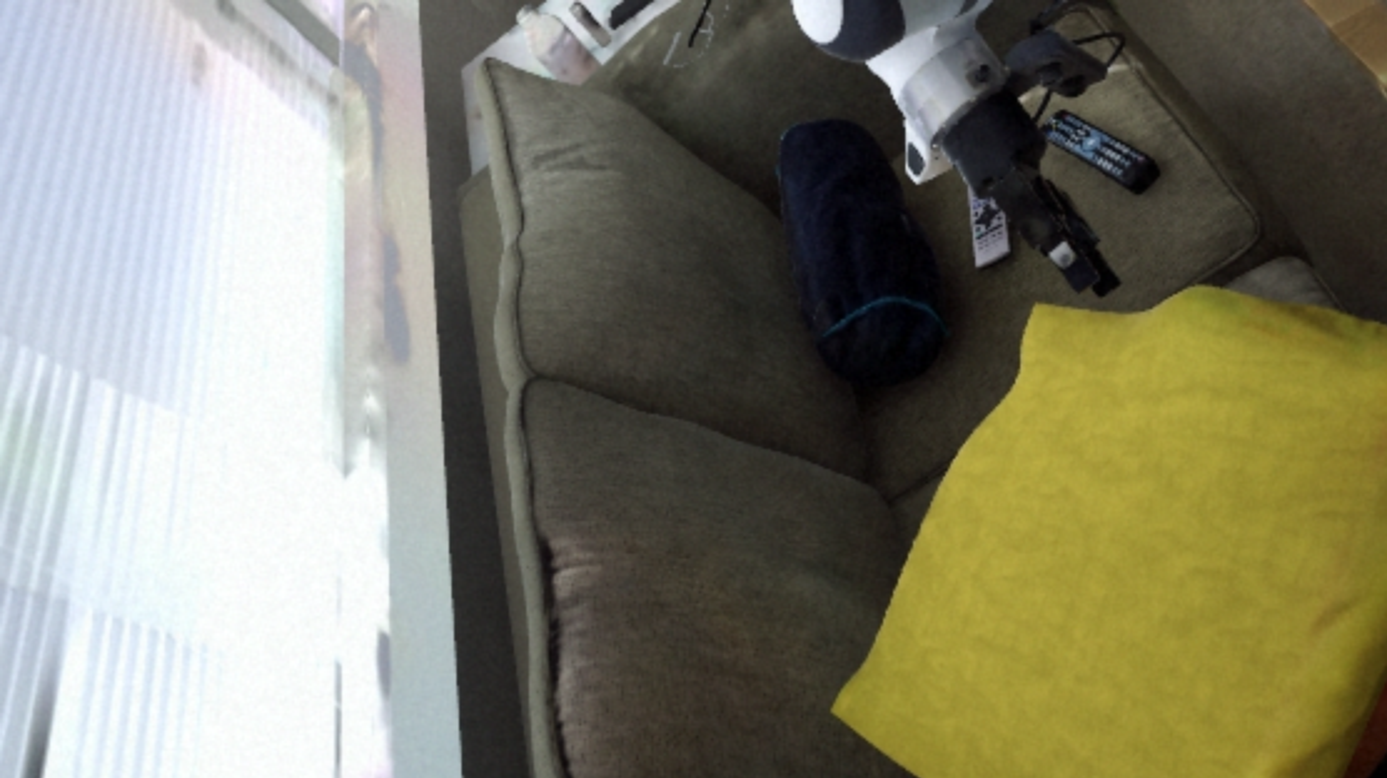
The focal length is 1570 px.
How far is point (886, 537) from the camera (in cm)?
177.0
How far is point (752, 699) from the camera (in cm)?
144.4
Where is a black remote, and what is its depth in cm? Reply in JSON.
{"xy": [1136, 178], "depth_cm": 189.9}
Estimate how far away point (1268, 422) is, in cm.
113.5
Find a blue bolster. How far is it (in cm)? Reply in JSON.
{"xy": [879, 263], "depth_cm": 195.9}
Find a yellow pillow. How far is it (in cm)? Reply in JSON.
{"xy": [1056, 624], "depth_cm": 122.1}
